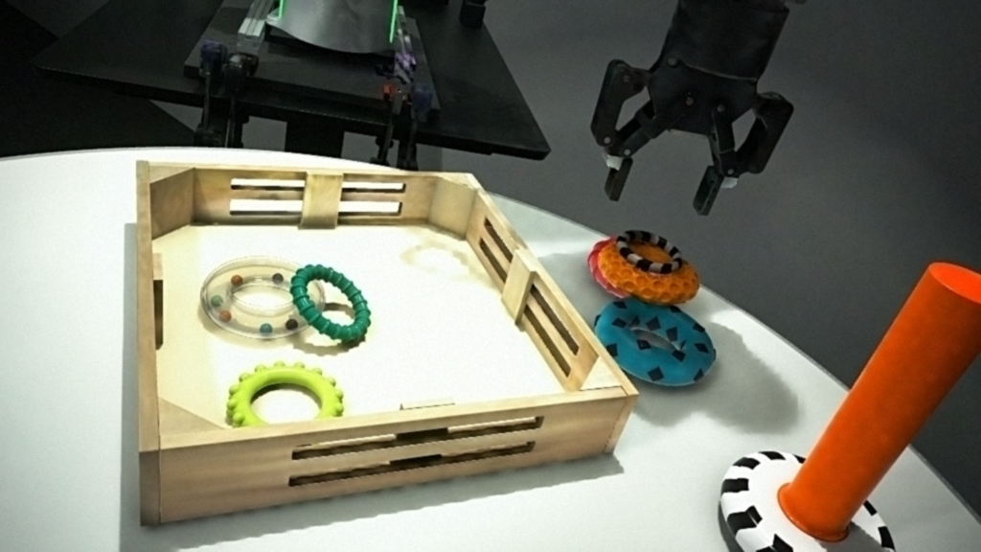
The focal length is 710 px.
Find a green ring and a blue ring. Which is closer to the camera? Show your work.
Green ring: pixel (302, 298), depth ≈ 47.3 cm
Blue ring: pixel (615, 319), depth ≈ 55.4 cm
Comparison: 47.3 < 55.4
Closer to the camera: green ring
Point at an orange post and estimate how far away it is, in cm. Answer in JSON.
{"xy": [830, 518], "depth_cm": 40.7}
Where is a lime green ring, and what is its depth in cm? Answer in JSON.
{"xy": [333, 397], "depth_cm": 43.2}
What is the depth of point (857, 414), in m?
0.381
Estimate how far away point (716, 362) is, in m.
0.590
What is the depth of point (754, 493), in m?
0.431
